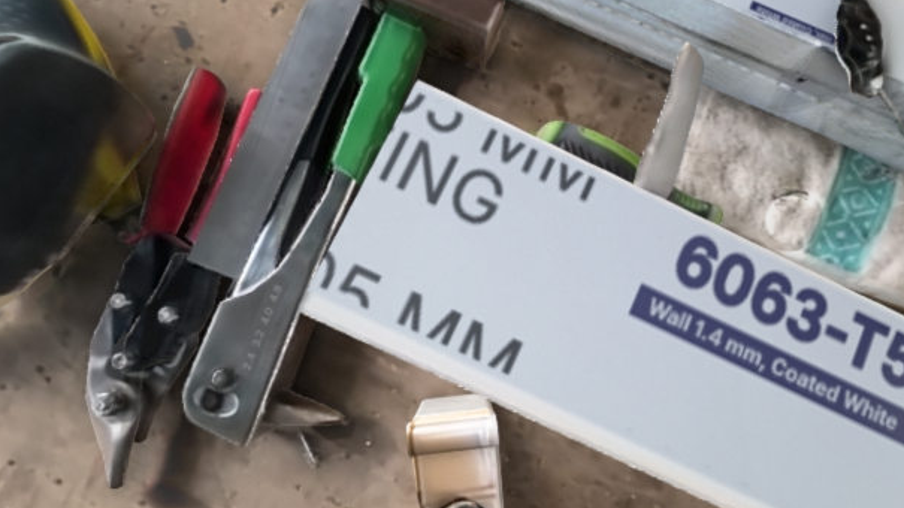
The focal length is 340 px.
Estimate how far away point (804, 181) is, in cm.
20.4
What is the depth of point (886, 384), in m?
0.070
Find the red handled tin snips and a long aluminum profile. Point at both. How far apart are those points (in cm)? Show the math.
Red handled tin snips: pixel (142, 362), depth ≈ 18.2 cm
Long aluminum profile: pixel (558, 281), depth ≈ 6.7 cm
Offset across the image ≈ 19.4 cm
Depth offset = 18.2 - 6.7 = 11.5 cm
Straight-line distance = √(offset across the image² + depth offset²) = √(19.4² + 11.5²) = 22.6 cm
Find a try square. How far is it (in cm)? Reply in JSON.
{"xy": [298, 81], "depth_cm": 19.0}
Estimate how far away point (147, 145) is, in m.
0.191
